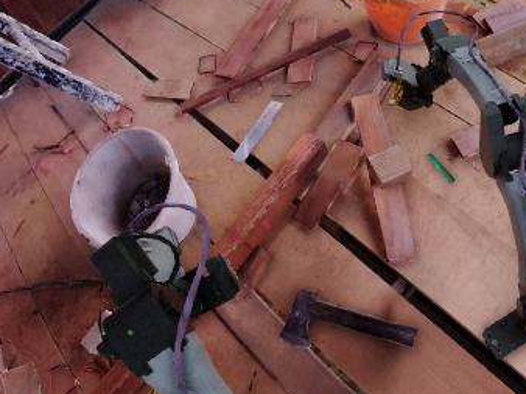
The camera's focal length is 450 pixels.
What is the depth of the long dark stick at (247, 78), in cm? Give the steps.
Actual size ≈ 52.5 cm
Edges: (180, 109), (350, 31)
Size in the image = sqrt((350 - 180)^2 + (109 - 31)^2) = 187 px
Distance = focal length * actual size / size in the image = 450 * 52.5 / 187 = 126.3 cm
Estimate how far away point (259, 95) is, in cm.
121.7
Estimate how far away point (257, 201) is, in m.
0.928
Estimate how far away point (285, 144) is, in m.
1.112
